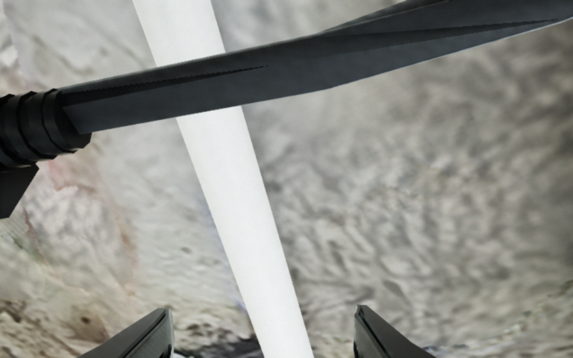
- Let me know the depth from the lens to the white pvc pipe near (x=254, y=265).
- 0.221 m
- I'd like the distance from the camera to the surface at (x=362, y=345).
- 0.121 m
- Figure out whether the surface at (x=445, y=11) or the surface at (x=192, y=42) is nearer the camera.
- the surface at (x=445, y=11)
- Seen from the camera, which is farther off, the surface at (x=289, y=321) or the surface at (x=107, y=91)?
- the surface at (x=289, y=321)
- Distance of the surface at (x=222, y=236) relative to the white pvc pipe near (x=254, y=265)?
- 0.022 m
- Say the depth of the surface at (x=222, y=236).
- 0.217 m
